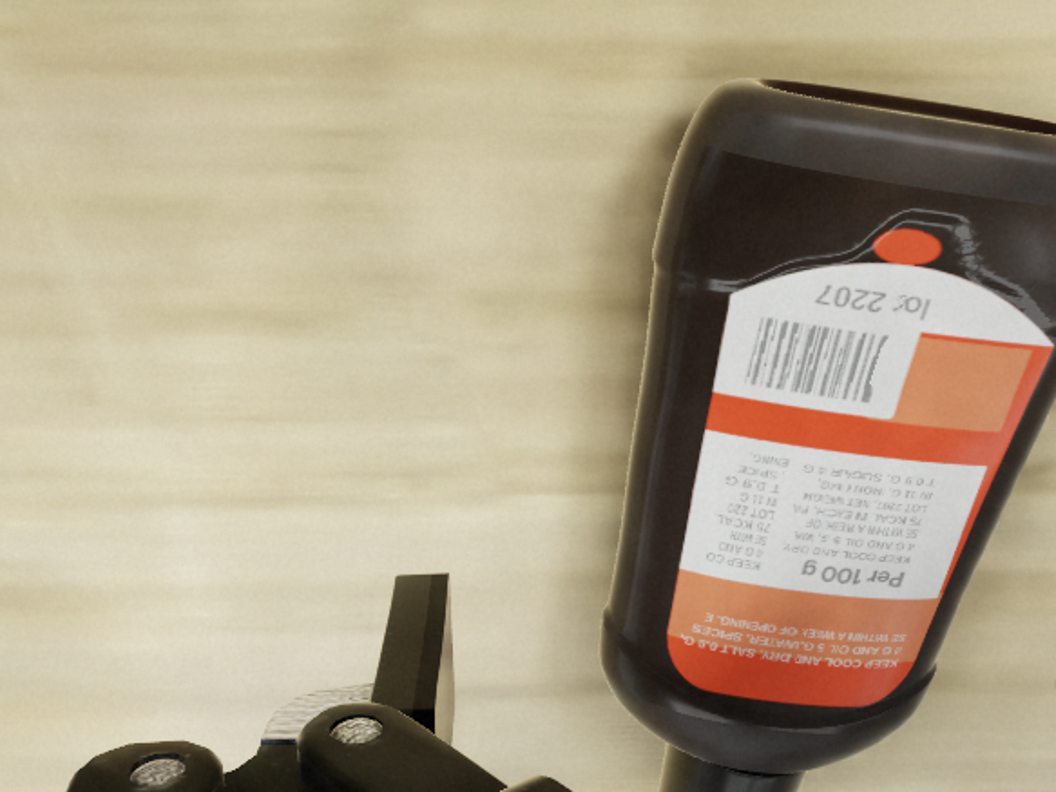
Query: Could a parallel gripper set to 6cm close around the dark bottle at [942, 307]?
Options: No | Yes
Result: No
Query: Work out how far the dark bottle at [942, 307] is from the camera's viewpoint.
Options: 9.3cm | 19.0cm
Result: 19.0cm
